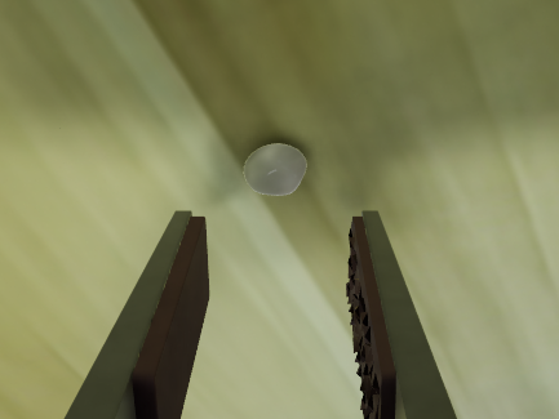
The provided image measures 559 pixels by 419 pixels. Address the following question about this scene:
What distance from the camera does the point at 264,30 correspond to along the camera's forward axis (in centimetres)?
14.6

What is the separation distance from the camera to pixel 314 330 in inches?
8.01

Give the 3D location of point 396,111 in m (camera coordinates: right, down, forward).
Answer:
(0.027, -0.023, 0.157)

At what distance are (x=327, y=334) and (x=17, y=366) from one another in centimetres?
9.6

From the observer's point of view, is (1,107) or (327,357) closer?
(1,107)

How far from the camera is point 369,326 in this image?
106 millimetres

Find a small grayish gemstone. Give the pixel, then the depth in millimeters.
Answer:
[271, 161], 158 millimeters

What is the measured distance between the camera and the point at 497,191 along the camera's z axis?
6.72 inches

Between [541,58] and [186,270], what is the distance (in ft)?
0.295

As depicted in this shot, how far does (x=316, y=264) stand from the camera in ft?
0.615

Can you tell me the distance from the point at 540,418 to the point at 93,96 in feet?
0.570

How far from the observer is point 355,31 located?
0.478 feet

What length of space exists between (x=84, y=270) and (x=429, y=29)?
11.1cm

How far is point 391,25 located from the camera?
145mm

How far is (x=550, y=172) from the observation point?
16.7 centimetres

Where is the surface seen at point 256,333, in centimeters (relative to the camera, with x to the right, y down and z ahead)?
(-0.7, 3.6, 20.5)
